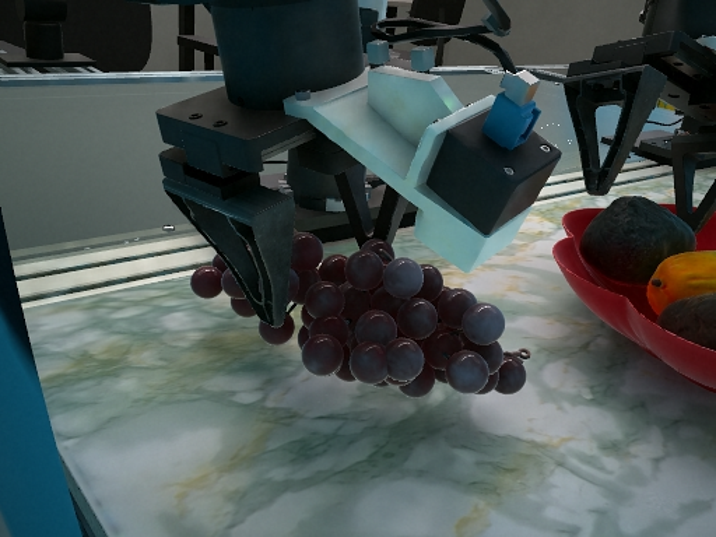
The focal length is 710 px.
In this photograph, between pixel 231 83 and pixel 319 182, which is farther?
pixel 319 182

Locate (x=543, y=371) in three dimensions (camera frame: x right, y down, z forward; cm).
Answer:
(10.3, 5.7, 39.3)

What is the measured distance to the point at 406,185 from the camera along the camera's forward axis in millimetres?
244

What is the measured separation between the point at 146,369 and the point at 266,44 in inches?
7.16

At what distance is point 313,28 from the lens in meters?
0.255

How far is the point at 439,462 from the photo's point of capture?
1.026 ft

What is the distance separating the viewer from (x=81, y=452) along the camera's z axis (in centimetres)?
29.6

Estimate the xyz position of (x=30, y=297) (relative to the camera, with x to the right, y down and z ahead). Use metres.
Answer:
(-0.194, 0.017, 0.420)

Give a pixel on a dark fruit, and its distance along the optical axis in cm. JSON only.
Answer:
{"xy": [642, 224], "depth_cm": 42.9}

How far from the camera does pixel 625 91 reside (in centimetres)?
41.3

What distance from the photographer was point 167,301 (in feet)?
1.394

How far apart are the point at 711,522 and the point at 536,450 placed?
0.075 m

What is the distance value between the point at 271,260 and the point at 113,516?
0.370 feet

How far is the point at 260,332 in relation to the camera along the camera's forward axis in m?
0.349

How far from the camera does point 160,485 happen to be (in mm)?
283

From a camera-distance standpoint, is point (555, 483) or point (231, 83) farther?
point (555, 483)

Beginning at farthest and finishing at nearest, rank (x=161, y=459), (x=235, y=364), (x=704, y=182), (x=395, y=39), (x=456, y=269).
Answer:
(x=704, y=182) → (x=456, y=269) → (x=235, y=364) → (x=161, y=459) → (x=395, y=39)

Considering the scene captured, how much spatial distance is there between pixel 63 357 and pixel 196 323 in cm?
7.4
